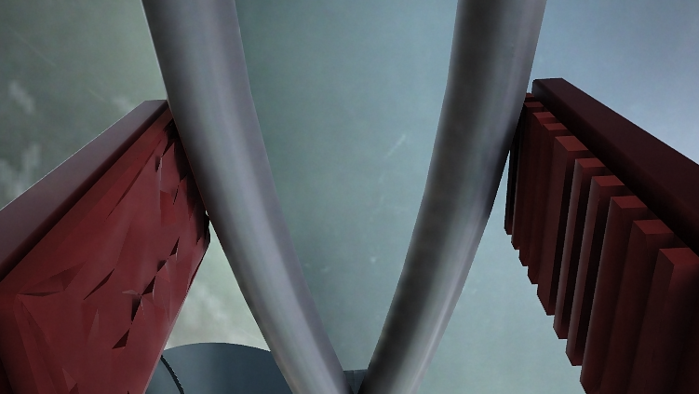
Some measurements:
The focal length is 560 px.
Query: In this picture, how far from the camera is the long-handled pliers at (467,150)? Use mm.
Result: roughly 68 mm
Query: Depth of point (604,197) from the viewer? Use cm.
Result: roughly 4.8 cm
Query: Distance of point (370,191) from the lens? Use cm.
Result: roughly 39.0 cm
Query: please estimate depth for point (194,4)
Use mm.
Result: roughly 56 mm
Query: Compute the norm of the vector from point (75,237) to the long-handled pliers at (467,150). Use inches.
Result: roughly 1.7 in
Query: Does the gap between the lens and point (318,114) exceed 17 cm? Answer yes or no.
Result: yes
